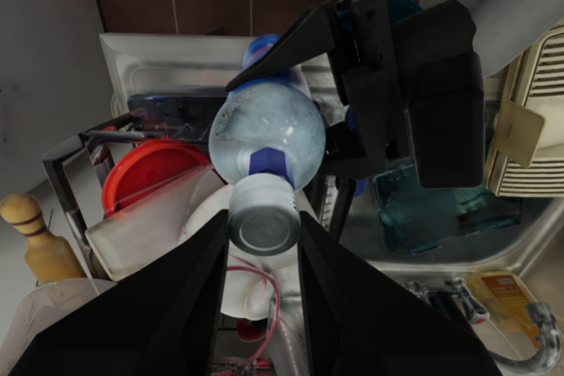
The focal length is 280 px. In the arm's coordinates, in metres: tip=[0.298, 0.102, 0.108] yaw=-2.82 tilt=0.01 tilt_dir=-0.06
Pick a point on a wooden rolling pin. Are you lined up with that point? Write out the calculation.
Wooden rolling pin: at (45, 260)
Spot straight below the gripper: (265, 167)
Error right in the picture ≈ -0.227 m
Error up in the picture ≈ -0.152 m
Picture right, in the arm's axes = (cos(yaw), sin(yaw)) = (cos(-2.82), sin(-2.82)) = (-0.949, -0.316)
Picture up, in the arm's axes = (-sin(yaw), cos(yaw)) = (0.316, -0.949)
Move = error right · picture right + error up · picture up = -0.227 · (-0.949, -0.316) + (-0.152) · (0.316, -0.949) = (0.167, 0.216) m
New position = tip + move = (0.298, 0.102) + (0.167, 0.216) = (0.465, 0.318) m
Distance to move = √(0.167² + 0.216²) = 0.273 m
Lined up (within 0.02 m)? 0.273 ≥ 0.02, so no
